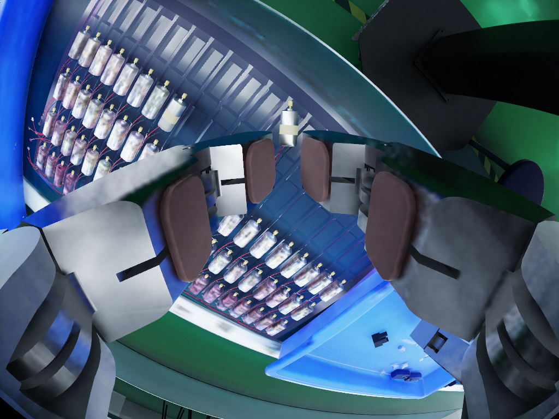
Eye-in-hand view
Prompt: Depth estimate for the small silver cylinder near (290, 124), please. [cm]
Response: 14.5

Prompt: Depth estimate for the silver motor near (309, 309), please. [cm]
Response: 22.8

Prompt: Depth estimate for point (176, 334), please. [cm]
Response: 31.9

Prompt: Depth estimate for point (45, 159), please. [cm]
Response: 16.2

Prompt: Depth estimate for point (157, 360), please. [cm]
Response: 37.7

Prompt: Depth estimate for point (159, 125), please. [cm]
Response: 14.9

